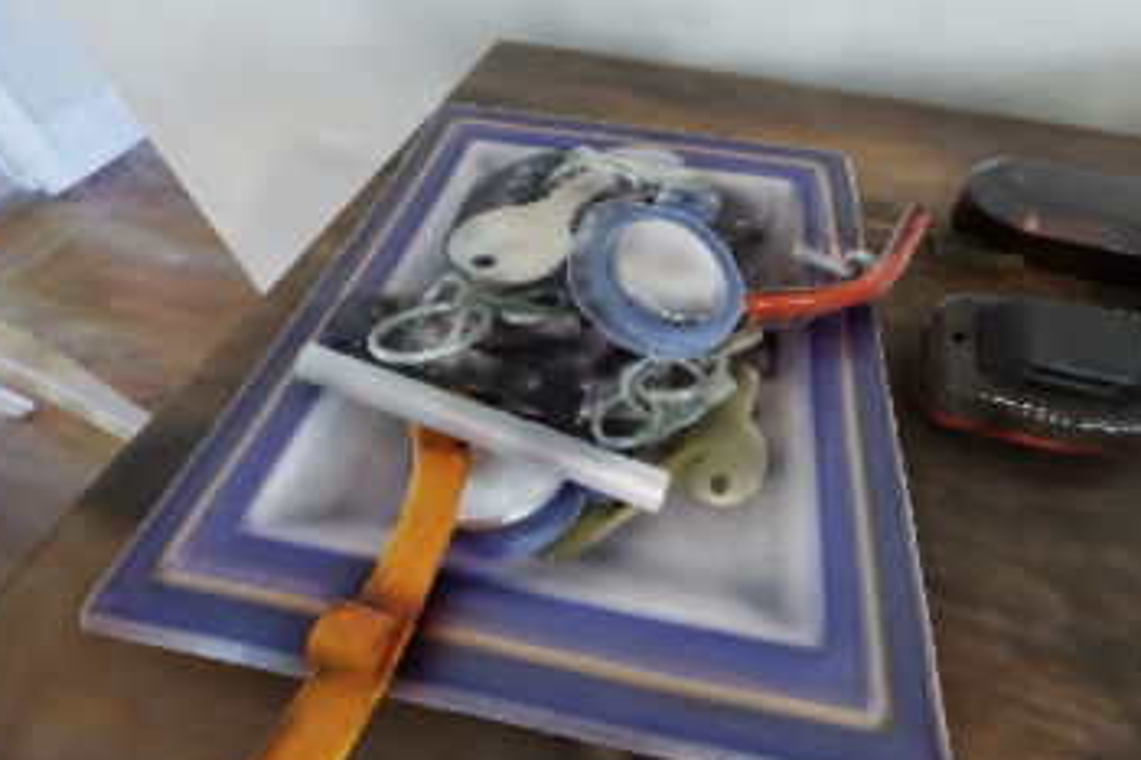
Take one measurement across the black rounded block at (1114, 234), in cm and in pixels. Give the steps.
Real span ≈ 3.6 cm
Edge pixels: (1106, 283), (1124, 176)
Apparent span = √((1124 − 1106)² + (283 − 176)²) = 109 px
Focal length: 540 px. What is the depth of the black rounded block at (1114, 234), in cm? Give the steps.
Depth = focal length × real span ÷ apparent span = 540 × 3.6 ÷ 109 = 17.8 cm
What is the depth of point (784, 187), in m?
0.175
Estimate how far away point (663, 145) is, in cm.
18.3
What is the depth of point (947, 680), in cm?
11.0
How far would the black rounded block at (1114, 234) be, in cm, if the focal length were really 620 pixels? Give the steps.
Depth = focal length × real span ÷ apparent span = 620 × 3.6 ÷ 109 = 20.5 cm
